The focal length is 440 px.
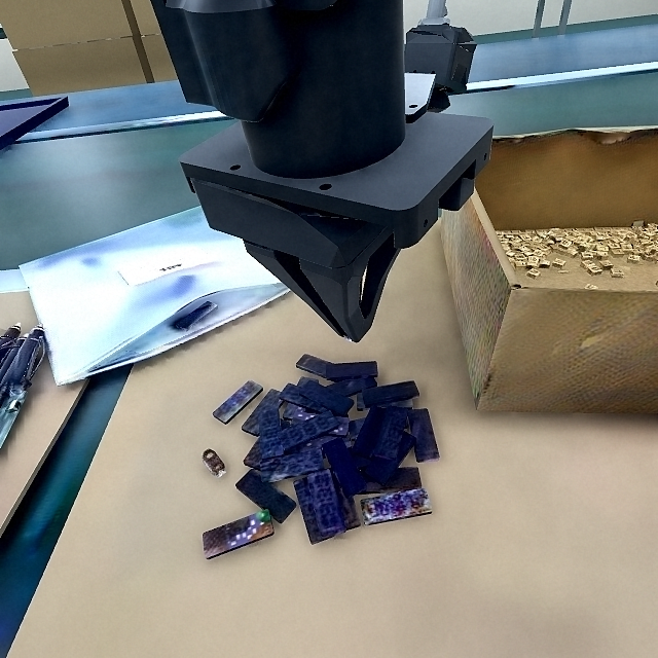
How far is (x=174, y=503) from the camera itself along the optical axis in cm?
18.9

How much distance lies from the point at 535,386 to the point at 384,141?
0.415 ft

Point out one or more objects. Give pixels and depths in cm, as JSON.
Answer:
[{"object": "dark rectangular block", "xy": [401, 476], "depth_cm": 18.6}, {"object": "flat rectangular block", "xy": [419, 498], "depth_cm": 17.8}]

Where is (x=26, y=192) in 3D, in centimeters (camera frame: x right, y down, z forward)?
(-35.5, -16.0, 51.1)

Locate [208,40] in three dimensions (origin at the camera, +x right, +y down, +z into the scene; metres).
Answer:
(-0.032, -0.077, 0.116)

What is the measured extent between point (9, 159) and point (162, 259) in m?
0.47

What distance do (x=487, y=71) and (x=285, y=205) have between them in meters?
0.75

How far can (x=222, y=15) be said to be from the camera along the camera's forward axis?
4.25 inches

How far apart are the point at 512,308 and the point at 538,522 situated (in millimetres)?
83

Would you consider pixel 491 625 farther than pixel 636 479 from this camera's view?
No

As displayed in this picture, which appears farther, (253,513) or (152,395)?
(152,395)

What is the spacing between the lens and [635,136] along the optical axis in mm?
281

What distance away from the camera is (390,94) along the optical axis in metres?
0.13

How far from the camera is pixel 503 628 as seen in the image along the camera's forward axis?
0.473 feet

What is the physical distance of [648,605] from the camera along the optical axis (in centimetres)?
14.5

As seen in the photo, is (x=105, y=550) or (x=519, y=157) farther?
(x=519, y=157)

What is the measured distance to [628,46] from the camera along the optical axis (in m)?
0.77

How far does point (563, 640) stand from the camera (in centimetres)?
14.0
